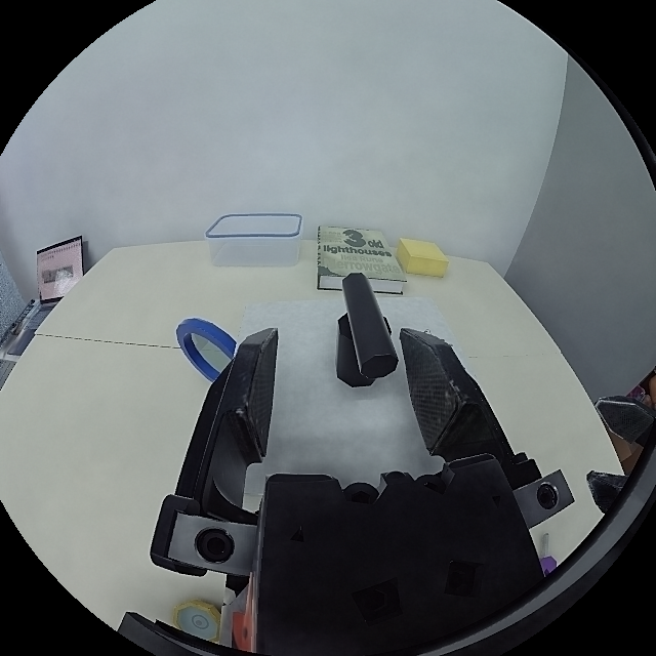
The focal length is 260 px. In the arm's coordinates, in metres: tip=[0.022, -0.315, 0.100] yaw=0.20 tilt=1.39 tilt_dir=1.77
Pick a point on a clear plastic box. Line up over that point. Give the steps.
Clear plastic box: at (264, 230)
Going straight down, the gripper lands at: (337, 356)
Gap right in the image ≈ -0.116 m
Gap up in the image ≈ 0.414 m
Image right, in the arm's axes = (cos(yaw), sin(yaw)) = (cos(0.20), sin(0.20)) = (0.980, 0.199)
Image up, in the arm's axes = (-sin(yaw), cos(yaw)) = (-0.199, 0.980)
Move = gap right * image right + gap up * image up = -0.116 * (0.980, 0.199) + 0.414 * (-0.199, 0.980) = (-0.196, 0.383) m
New position = tip + move = (0.022, -0.315) + (-0.196, 0.383) = (-0.174, 0.068) m
Distance to move = sqrt((-0.196)^2 + 0.383^2) = 0.430 m
Lined up to begin with (within 0.02 m)? 0.430 >= 0.02, so no
